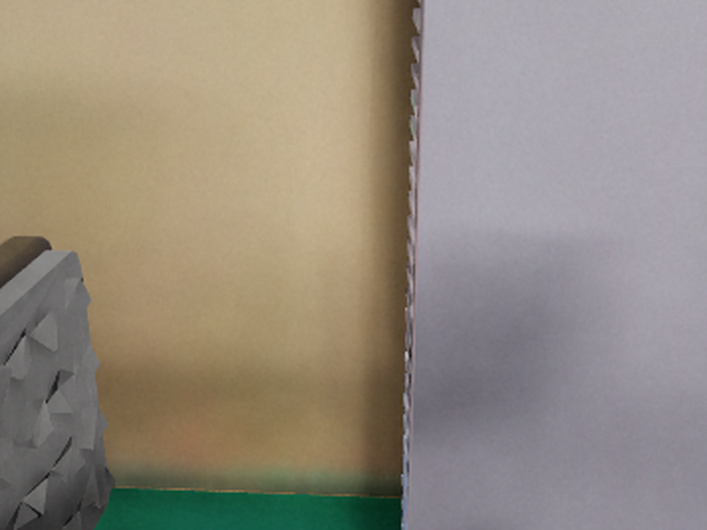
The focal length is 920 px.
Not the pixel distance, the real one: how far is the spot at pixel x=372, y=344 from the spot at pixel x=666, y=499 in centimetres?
Approx. 4.5cm.
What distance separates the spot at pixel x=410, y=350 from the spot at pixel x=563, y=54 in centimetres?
Approx. 4.4cm.
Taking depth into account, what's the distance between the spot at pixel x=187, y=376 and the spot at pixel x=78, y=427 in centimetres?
Approx. 5.6cm.
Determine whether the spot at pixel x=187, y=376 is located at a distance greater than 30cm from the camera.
No.
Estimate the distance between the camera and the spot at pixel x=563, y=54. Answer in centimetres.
Approx. 9.9cm.
